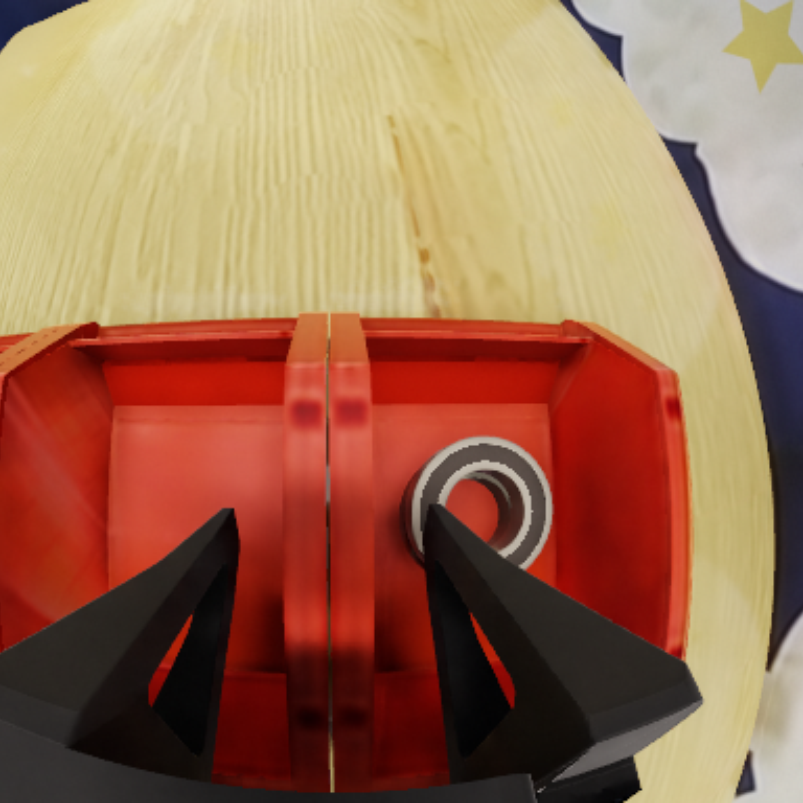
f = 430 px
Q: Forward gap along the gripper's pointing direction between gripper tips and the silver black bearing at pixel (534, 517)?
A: 2.4 cm
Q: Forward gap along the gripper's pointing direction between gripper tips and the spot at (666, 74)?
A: 23.1 cm
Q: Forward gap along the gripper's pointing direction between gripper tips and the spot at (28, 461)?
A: 1.2 cm
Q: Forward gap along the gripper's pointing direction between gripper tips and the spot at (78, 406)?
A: 4.8 cm
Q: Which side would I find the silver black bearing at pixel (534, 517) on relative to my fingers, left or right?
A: Right
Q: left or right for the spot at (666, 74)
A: Right
